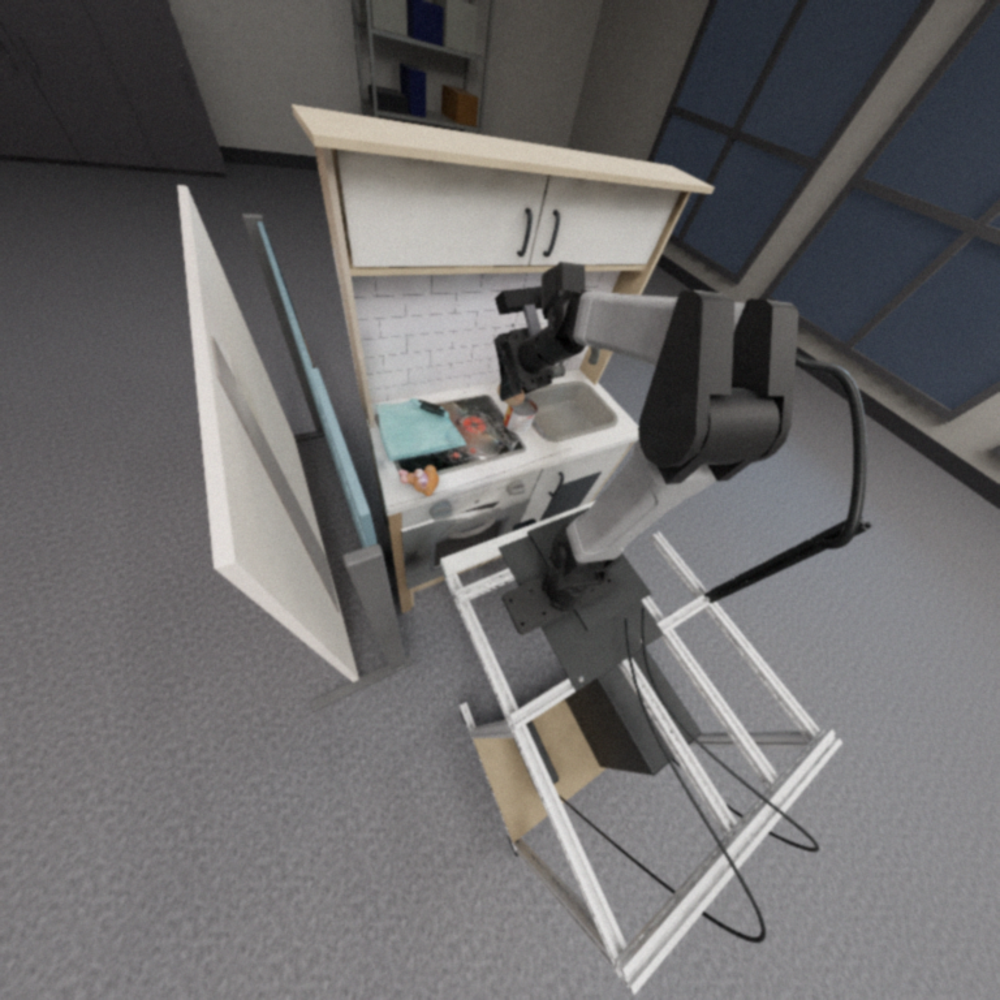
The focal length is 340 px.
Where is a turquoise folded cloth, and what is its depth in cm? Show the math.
Position in the image: (429, 419)
Edge pixels: (380, 433), (450, 420)
Size in the image = √((450 - 380)² + (433 - 420)²) = 71 px
Physical size ≈ 14.4 cm
Distance = focal length · physical size / size in the image = 340 · 14.4 / 71 = 69.0 cm
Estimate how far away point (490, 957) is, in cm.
74.5
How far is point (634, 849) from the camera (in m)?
0.89
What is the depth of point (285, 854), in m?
0.78
